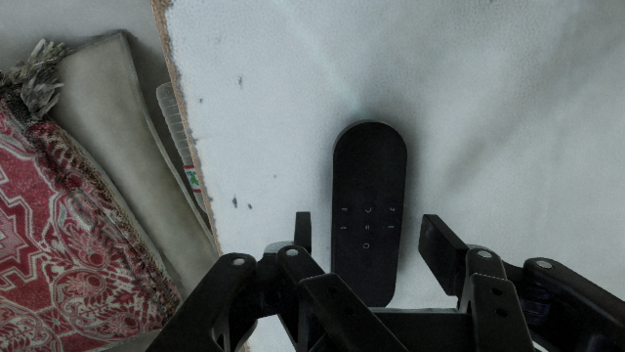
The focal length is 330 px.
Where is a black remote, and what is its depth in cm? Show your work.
Pixel: (355, 162)
Endpoints: (330, 212), (403, 214)
Size in pixels = sqrt((403 - 330)^2 + (214 - 212)^2) = 73 px
True size: about 3.7 cm
Depth = focal length * true size / size in pixels = 330 * 3.7 / 73 = 16.7 cm
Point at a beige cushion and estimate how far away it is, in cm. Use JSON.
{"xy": [113, 88], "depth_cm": 36.9}
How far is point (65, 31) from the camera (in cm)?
37.1
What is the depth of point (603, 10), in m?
0.150
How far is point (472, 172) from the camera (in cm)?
17.5
